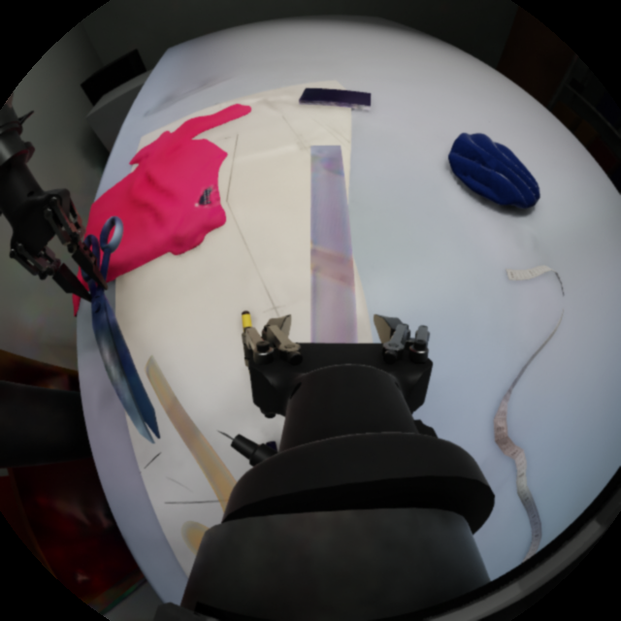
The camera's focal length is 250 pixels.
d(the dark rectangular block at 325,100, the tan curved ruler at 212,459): 0.67 m.
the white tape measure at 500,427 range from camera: 0.23 m.
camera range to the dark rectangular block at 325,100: 0.42 m.
